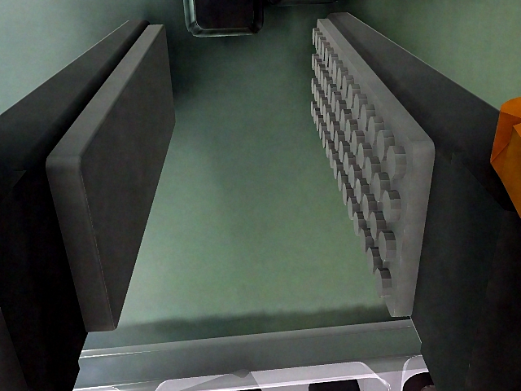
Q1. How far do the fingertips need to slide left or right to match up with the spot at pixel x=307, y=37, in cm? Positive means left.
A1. -1.4

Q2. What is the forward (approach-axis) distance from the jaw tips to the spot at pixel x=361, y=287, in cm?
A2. 0.8

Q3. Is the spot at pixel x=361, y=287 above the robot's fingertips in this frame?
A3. no

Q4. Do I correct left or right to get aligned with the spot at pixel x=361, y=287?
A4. right

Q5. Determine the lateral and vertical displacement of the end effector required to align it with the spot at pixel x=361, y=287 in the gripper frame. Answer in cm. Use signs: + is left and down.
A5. -3.2, 6.1

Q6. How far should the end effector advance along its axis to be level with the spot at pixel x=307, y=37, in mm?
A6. 8

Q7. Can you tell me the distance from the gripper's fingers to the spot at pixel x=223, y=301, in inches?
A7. 2.6

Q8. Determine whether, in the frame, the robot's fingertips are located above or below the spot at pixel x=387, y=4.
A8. below

